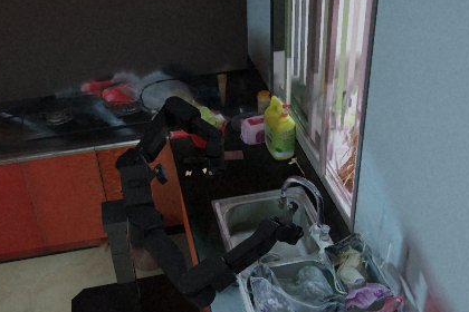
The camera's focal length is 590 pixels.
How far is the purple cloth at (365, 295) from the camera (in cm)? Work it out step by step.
True size ~ 14.8 cm
Edge pixels: (345, 303), (388, 288)
Size in the image = sqrt((388 - 345)**2 + (303 - 288)**2) = 46 px
Distance = focal length * true size / size in the image = 590 * 14.8 / 46 = 189.8 cm
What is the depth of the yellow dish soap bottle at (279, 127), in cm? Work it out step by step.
True size ~ 28.6 cm
Edge pixels: (279, 100), (279, 160)
Size in the image = 160 - 100 = 60 px
Distance = focal length * true size / size in the image = 590 * 28.6 / 60 = 281.2 cm
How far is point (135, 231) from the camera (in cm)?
211.1
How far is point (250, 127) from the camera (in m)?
2.943
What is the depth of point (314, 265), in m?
2.299
